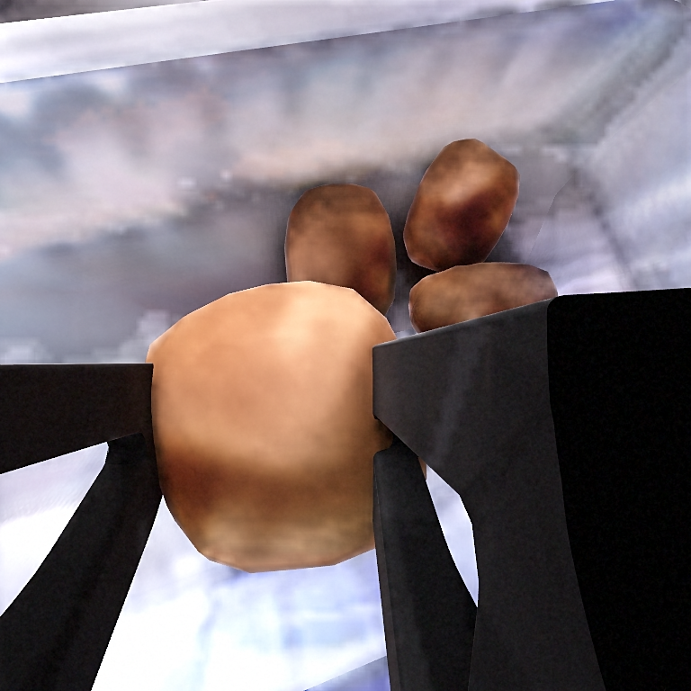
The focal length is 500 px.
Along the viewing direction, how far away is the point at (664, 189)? 133 mm
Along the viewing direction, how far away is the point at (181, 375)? 73 mm
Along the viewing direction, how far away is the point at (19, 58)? 84 mm
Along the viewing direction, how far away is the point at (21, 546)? 113 mm
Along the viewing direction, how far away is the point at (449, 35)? 103 mm
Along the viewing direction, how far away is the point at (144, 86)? 92 mm
